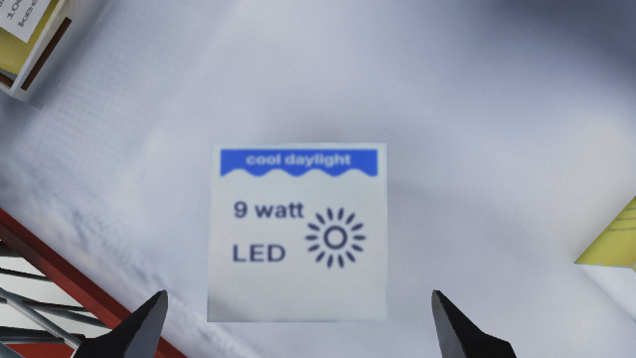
Give the lateral move that would center the gripper on the spot at pixel (x=5, y=0). Answer in centimeters. left by 13.4
Tell me if the spot at pixel (x=23, y=97) is further right than the fingers. Answer yes or no. No.
Estimate the sideways and vertical offset of the spot at pixel (x=297, y=214) from the gripper's line of sight. Answer in centimeters. left by 0.1, up by 1.9
From the fingertips, how far forward (along the gripper axis) is the spot at pixel (x=23, y=97), in centimeters? 11.1
How far in front of the end effector tip, along its axis, is the spot at pixel (x=5, y=0), in centimeters? 11.4
